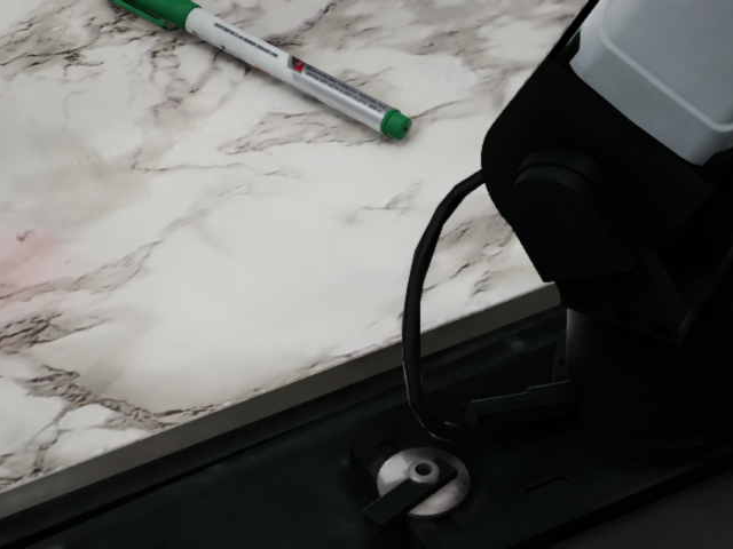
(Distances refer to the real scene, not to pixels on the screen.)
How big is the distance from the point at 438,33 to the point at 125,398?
0.217 meters

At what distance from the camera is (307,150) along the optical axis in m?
1.124

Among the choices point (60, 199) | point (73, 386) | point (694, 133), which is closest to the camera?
point (694, 133)

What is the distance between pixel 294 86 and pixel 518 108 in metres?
0.238

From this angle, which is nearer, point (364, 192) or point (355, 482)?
point (355, 482)

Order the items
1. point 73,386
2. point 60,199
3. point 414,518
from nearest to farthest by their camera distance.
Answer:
point 414,518 < point 73,386 < point 60,199

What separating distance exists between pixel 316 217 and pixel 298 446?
111mm

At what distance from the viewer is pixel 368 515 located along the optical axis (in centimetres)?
96.6

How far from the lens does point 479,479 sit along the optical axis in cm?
98.4

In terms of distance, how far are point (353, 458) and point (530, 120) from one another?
13.9 centimetres

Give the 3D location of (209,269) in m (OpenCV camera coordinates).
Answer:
(-0.054, -0.002, 1.080)

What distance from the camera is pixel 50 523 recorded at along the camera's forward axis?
1012mm

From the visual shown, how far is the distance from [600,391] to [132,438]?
156mm

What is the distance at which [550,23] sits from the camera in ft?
3.858

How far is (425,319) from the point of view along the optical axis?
3.483 feet

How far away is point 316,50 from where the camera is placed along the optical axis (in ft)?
3.821

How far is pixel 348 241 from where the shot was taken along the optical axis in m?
1.090

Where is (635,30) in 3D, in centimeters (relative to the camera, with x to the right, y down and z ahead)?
(7.6, -6.9, 88.3)

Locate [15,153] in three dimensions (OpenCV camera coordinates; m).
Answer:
(-0.126, -0.043, 1.124)

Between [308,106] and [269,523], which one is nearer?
[269,523]

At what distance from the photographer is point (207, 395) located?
3.400ft

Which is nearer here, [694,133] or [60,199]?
[694,133]

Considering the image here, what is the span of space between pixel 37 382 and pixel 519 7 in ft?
0.847
